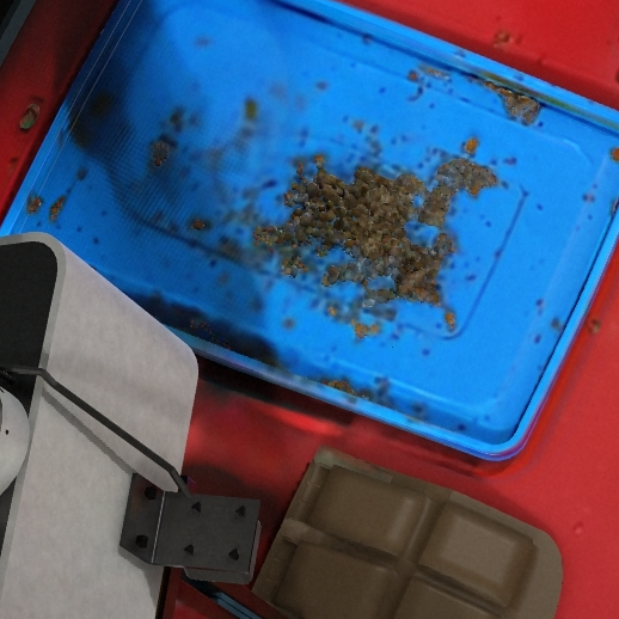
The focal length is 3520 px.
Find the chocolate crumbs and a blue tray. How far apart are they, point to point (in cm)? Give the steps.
Chocolate crumbs: pixel (385, 216), depth ≈ 141.6 cm
Blue tray: pixel (219, 36), depth ≈ 145.4 cm
Gap across the image ≈ 10.2 cm
Depth gap = 145.4 − 141.6 = 3.8 cm
Distance = √(gap across the image² + depth gap²) = √(10.2² + 3.8²) = 10.9 cm
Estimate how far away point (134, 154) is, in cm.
143.1
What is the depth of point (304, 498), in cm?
136.2
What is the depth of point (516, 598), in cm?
135.0
